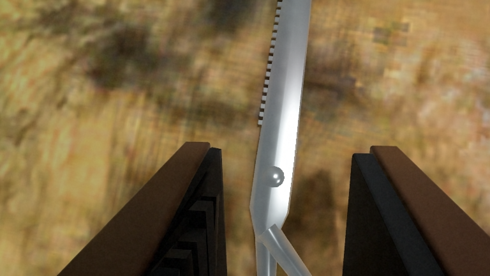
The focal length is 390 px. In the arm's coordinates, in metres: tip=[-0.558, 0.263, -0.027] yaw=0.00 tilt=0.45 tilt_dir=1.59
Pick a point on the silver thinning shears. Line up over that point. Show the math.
Silver thinning shears: at (271, 186)
Where the gripper would land: (286, 210)
Gap right in the image: about -0.003 m
Gap up in the image: about 0.005 m
Image right, in the arm's axes = (cos(yaw), sin(yaw)) = (cos(0.00), sin(0.00)) = (1.000, 0.000)
Image up, in the arm's axes = (-sin(yaw), cos(yaw)) = (0.000, 1.000)
Move = gap right * image right + gap up * image up = -0.003 * (1.000, 0.000) + 0.005 * (0.000, 1.000) = (-0.003, 0.005) m
New position = tip + move = (-0.558, 0.263) + (-0.003, 0.005) = (-0.561, 0.268) m
Length of the move = sqrt((-0.003)^2 + 0.005^2) = 0.006 m
Lined up to begin with (within 0.02 m)? 0.006 < 0.02, so yes
